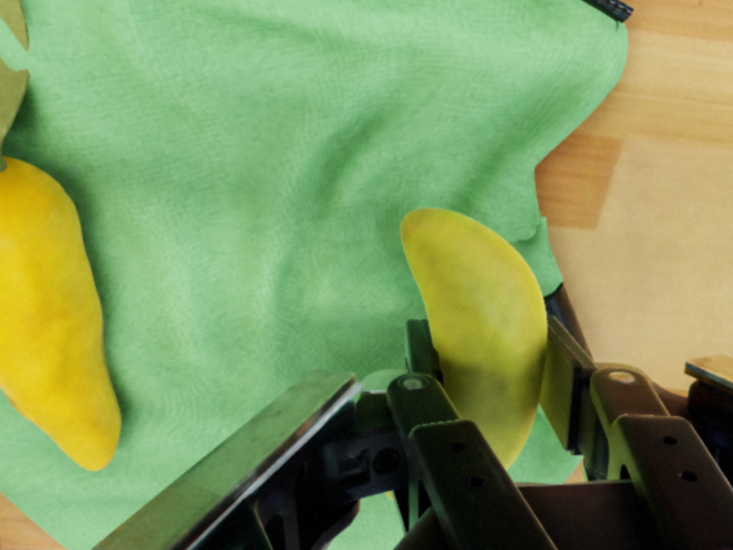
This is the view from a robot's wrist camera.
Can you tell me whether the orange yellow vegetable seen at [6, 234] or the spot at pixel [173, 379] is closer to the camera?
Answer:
orange yellow vegetable seen at [6, 234]
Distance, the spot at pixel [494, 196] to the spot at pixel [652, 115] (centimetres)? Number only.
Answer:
5.3
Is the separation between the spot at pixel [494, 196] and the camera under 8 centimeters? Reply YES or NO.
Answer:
NO
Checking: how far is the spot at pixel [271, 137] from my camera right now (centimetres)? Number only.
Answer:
17.1
